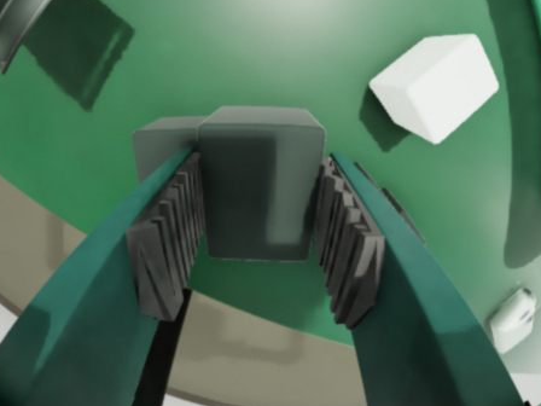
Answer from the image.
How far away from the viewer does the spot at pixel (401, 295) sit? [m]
The depth is 0.032 m.
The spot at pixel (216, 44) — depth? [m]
0.116 m or so.
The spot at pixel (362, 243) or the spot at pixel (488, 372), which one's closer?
The spot at pixel (488, 372) is closer to the camera.
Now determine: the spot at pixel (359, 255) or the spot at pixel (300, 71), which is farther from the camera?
The more distant is the spot at pixel (300, 71).
